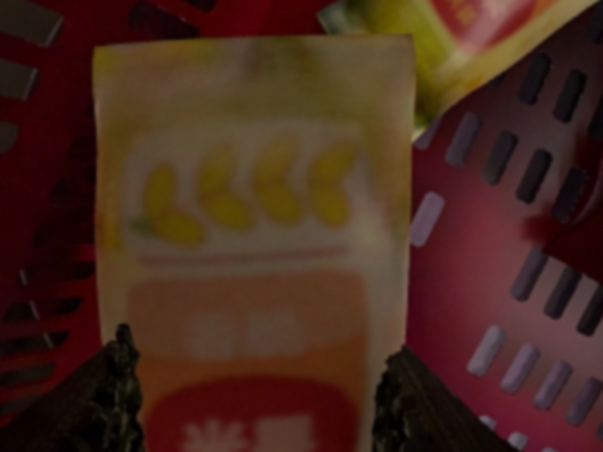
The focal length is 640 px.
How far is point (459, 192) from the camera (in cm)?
17.5
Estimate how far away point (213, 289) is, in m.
0.079
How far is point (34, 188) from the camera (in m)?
0.143
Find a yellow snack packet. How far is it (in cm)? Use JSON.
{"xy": [217, 238], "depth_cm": 7.8}
